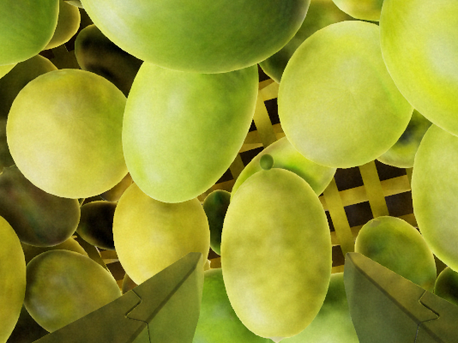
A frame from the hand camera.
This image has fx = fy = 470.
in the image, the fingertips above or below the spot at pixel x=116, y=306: Above
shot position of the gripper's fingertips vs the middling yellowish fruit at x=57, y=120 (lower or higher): Lower
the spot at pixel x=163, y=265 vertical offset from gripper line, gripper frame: Down by 0.012 m
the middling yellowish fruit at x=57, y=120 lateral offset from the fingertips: Left by 0.065 m
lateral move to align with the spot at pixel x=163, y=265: Left by 0.038 m
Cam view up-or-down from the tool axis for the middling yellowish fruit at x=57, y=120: Up
